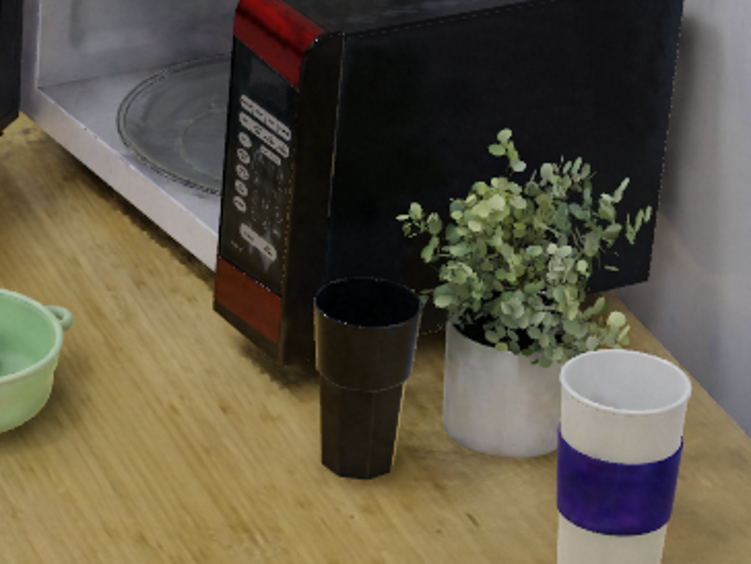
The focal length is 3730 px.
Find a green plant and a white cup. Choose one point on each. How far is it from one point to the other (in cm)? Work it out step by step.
Green plant: at (498, 346), depth ~ 267.5 cm
White cup: at (599, 503), depth ~ 250.1 cm
Offset in the image plane ~ 10.8 cm
Depth offset = 267.5 - 250.1 = 17.4 cm
Total distance = sqrt(offset in the image plane**2 + depth offset**2) = sqrt(10.8**2 + 17.4**2) = 20.5 cm
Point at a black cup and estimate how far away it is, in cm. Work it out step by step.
Location: (368, 424)
Edge pixels: (368, 277), (368, 479)
Size in the image = 479 - 277 = 202 px
Actual size ~ 14.5 cm
Depth = focal length * actual size / size in the image = 3730 * 14.5 / 202 = 267.7 cm
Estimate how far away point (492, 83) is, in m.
2.778
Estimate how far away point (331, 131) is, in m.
2.714
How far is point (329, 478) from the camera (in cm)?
268.4
